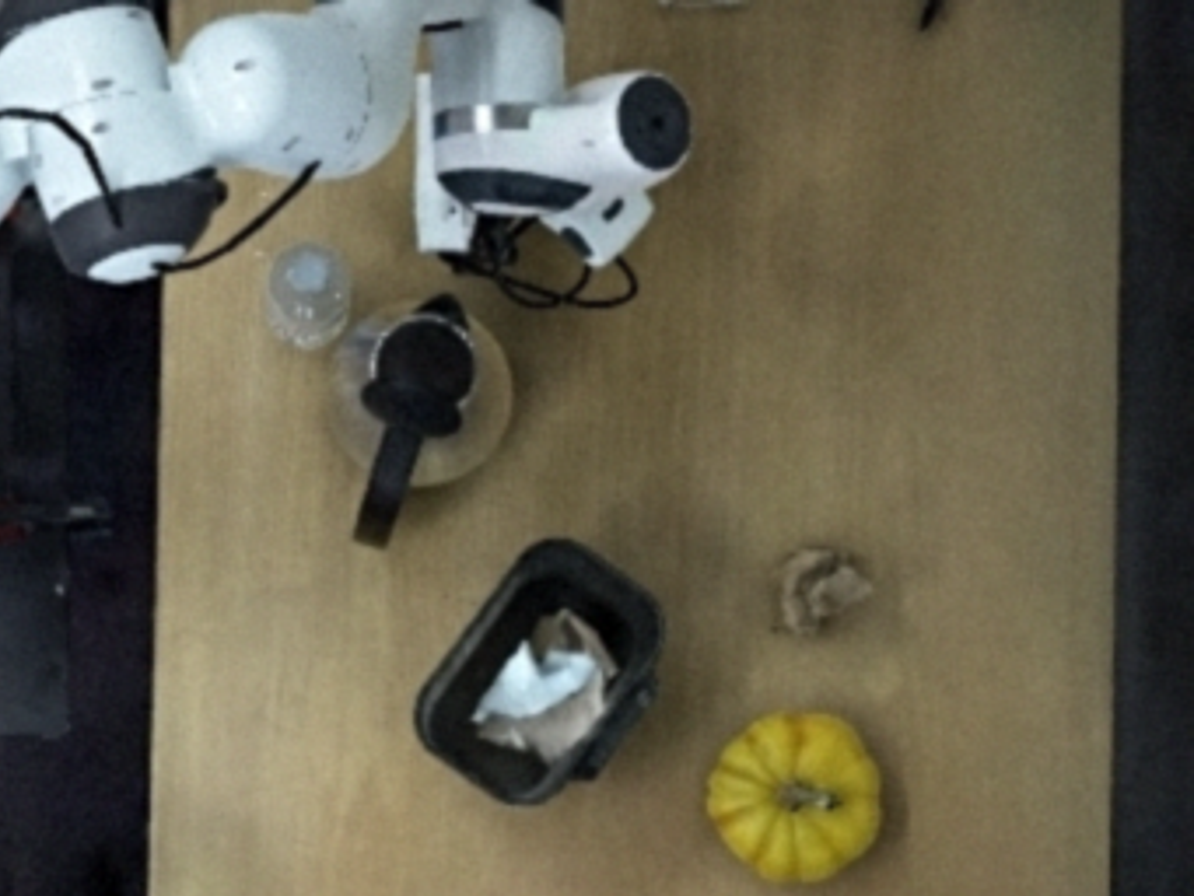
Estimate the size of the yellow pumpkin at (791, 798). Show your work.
Physical size ≈ 12.8 cm
Edges: (708, 798), (877, 798)
Size in pixels = 877 - 708 = 169 px
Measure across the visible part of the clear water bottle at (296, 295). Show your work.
Physical size ≈ 6.2 cm
Edges: (266, 295), (350, 295)
Size in pixels = 350 - 266 = 84 px
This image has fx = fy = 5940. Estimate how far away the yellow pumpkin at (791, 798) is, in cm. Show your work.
Distance = focal length · physical size / size in pixels = 5940 · 12.8 / 169 = 449.9 cm
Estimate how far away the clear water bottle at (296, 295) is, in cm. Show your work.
Distance = focal length · physical size / size in pixels = 5940 · 6.2 / 84 = 438.4 cm
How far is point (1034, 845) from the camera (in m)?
4.545
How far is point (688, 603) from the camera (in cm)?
455.7
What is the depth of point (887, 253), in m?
4.580
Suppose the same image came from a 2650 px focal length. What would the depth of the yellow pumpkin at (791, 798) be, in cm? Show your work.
Distance = focal length · physical size / size in pixels = 2650 · 12.8 / 169 = 200.7 cm
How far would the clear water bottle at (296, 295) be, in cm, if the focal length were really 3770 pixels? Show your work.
Distance = focal length · physical size / size in pixels = 3770 · 6.2 / 84 = 278.3 cm
